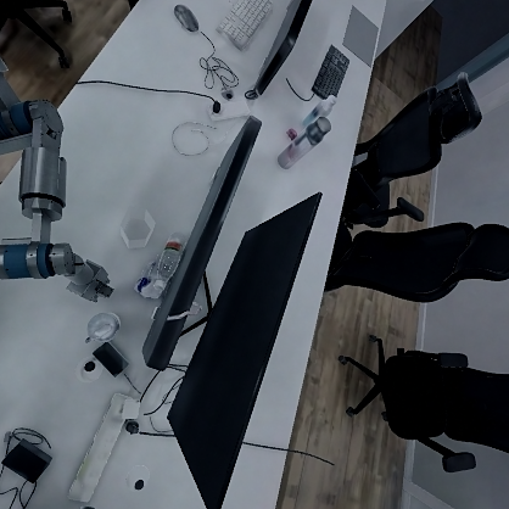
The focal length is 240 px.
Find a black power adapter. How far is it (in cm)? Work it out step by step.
Location: (101, 353)
Endpoints: (99, 347), (122, 370)
Size in pixels = sqrt((122 - 99)^2 + (370 - 347)^2) = 33 px
Actual size ≈ 9.8 cm
Depth = focal length * actual size / size in pixels = 240 * 9.8 / 33 = 71.3 cm
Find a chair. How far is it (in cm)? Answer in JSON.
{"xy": [418, 378], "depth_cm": 162.1}
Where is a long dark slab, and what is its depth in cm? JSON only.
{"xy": [180, 286], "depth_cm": 62.3}
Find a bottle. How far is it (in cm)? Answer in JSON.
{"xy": [311, 130], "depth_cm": 93.9}
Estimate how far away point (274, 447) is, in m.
0.89
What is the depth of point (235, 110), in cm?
107.8
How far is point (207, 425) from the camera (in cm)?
49.3
